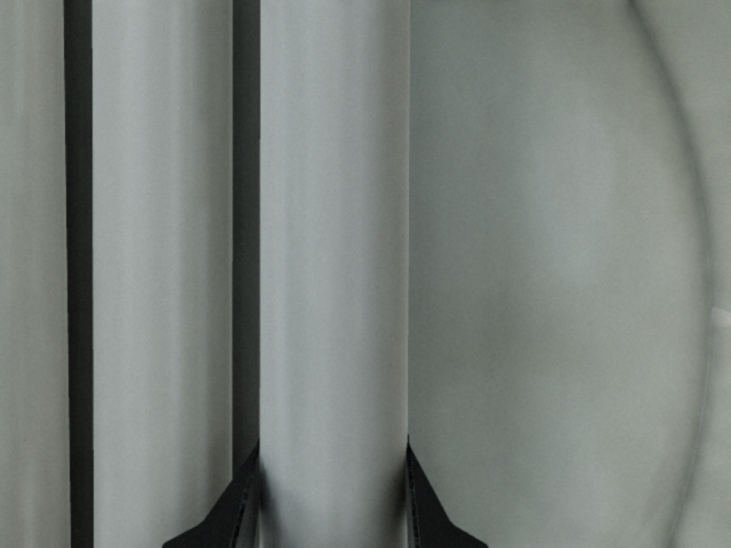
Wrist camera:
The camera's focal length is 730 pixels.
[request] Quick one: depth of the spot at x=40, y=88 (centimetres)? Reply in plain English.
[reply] Looking through the camera, the spot at x=40, y=88 is about 14.8 centimetres away.
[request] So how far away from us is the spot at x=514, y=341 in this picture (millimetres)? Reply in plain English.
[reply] In this image, the depth of the spot at x=514, y=341 is roughly 193 millimetres.
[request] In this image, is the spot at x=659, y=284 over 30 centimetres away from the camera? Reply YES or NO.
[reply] NO.
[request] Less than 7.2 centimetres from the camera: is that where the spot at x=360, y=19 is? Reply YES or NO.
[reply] NO.
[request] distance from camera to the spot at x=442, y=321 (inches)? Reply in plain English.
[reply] Looking through the camera, the spot at x=442, y=321 is about 7.4 inches away.
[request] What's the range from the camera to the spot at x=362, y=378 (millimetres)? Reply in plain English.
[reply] The camera sees the spot at x=362, y=378 at a depth of 133 millimetres.
